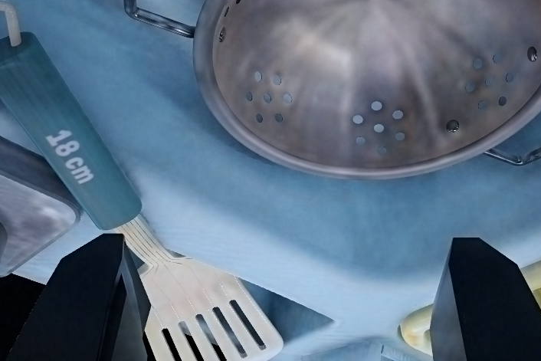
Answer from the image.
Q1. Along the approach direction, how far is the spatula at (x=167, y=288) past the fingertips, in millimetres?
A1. About 58 millimetres, forward only.

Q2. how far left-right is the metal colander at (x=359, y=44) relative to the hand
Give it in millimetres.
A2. Should be 21 millimetres right.

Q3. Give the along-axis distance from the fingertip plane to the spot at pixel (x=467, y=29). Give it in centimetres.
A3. Roughly 9.8 centimetres ahead of the tips.

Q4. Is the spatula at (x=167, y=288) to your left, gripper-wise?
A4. yep

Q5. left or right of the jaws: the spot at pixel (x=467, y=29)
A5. Right, as far as I can tell.

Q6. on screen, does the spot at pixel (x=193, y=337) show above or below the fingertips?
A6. In the camera image, the spot at pixel (x=193, y=337) is below the fingertips.

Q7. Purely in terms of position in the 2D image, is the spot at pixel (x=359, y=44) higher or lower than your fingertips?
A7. The spot at pixel (x=359, y=44) is higher in the 2D image.

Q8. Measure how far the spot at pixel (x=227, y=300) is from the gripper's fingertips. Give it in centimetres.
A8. 12.9 centimetres in a straight line.

